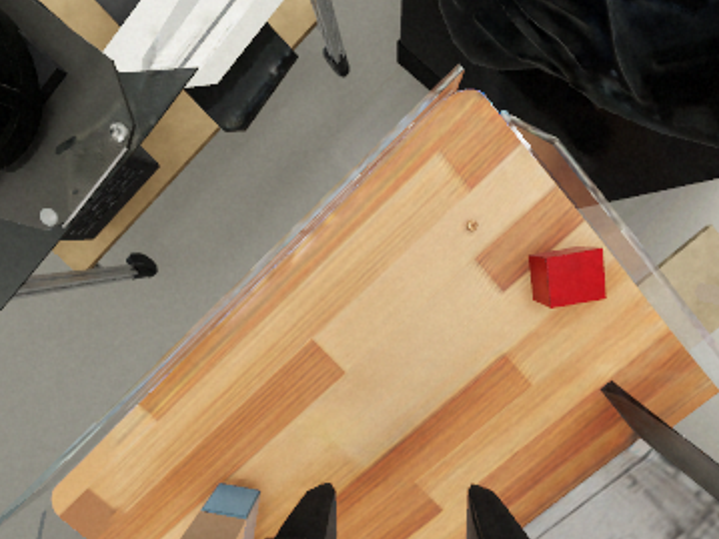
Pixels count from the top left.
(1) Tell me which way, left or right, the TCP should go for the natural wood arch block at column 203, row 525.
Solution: Left
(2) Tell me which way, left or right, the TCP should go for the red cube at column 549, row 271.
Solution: Right
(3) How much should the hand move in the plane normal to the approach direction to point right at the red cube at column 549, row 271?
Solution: 0.082 metres right, then 0.091 metres up
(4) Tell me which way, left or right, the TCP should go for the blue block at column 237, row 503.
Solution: Left
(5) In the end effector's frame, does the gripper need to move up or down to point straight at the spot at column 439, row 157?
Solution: Up
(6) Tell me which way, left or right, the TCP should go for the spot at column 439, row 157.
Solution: Right
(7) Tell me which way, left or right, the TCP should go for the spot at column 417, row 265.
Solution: Right
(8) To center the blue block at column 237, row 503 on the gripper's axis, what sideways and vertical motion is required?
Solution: 0.105 metres left, then 0.060 metres down
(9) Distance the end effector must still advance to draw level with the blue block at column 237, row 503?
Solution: 0.083 metres
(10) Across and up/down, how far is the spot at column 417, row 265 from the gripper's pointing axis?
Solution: 0.012 metres right, then 0.092 metres up
